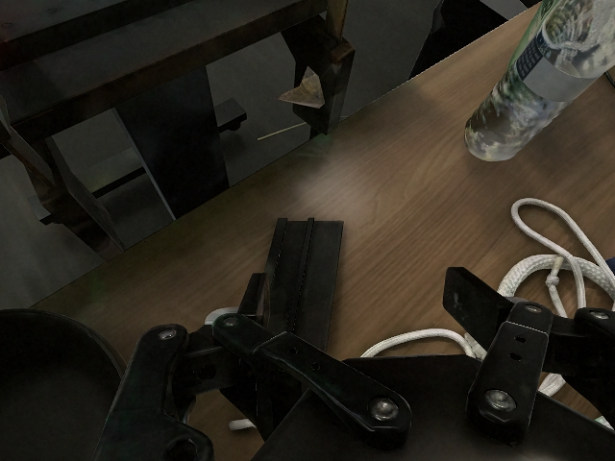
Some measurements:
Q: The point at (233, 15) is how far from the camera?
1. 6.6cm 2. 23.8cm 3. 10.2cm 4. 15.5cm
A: 2.
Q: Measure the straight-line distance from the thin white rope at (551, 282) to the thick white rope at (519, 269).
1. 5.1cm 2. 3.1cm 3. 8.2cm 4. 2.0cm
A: 2.
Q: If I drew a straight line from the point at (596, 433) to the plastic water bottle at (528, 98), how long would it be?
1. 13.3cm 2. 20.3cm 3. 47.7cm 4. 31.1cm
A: 4.
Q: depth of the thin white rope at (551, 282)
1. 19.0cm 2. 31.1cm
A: 2.
